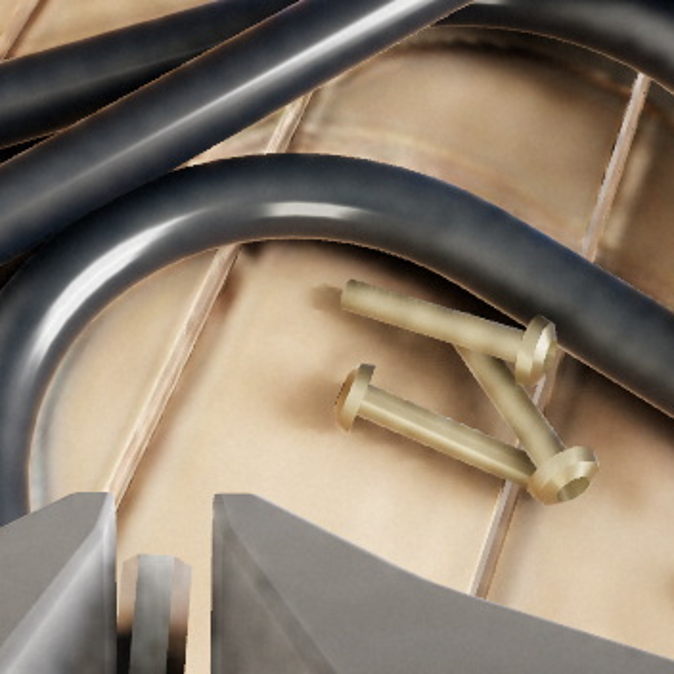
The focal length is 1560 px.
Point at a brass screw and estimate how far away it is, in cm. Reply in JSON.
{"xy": [389, 406], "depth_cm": 21.5}
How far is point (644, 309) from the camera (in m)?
0.22
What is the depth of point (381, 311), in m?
0.23
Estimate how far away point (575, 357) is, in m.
0.22
